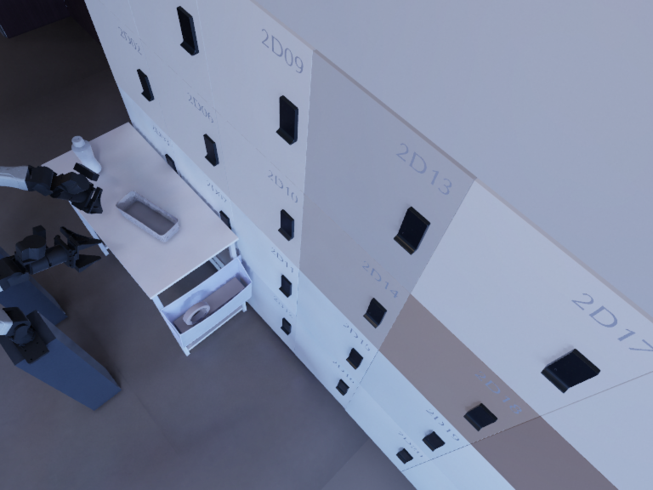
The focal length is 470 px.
Q: Less than 300 cm from the camera: is that where the locker door near (122, 66) is?
[A] No
[B] Yes
A: B
Q: Judging from the image, how far is the locker door near (122, 66) from the grey plastic basket near (153, 225)?
[A] 60 cm
[B] 35 cm
A: A
Q: What's the range from the camera to the point at (236, 424)?
[A] 225 cm
[B] 1922 cm
[C] 940 cm
[D] 460 cm
A: A
Q: How far away from the viewer does the point at (287, 487) sit?
[A] 393 cm
[B] 115 cm
[C] 213 cm
A: C
Q: Estimate the distance from the camera to the point at (201, 381).
[A] 234 cm
[B] 107 cm
A: A
Q: How far is it from the point at (236, 424) over to the white bottle near (88, 151)?
[A] 138 cm
[B] 68 cm
A: A
